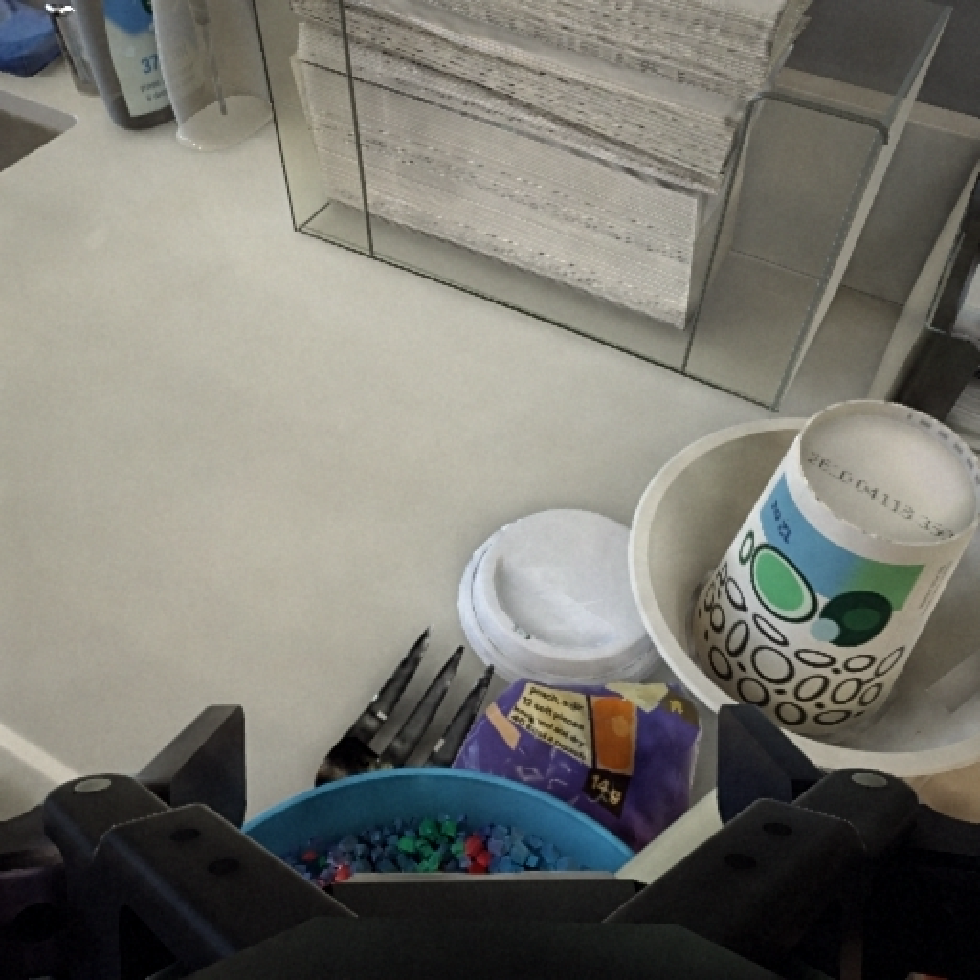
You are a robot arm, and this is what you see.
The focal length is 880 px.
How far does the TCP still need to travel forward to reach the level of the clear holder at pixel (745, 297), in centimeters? About 24.7 cm along the axis.
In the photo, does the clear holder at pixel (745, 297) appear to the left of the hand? No.
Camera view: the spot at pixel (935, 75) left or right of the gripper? Looks like right.
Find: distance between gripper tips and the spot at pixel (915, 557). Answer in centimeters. About 16.2 cm straight-line.
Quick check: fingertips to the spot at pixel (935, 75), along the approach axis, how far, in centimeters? 27.4 cm in the pointing direction.
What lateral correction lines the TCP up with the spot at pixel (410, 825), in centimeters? Maybe 2.4 cm left.
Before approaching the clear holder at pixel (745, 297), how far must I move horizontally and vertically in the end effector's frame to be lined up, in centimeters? Go 12.0 cm right and 12.2 cm up.
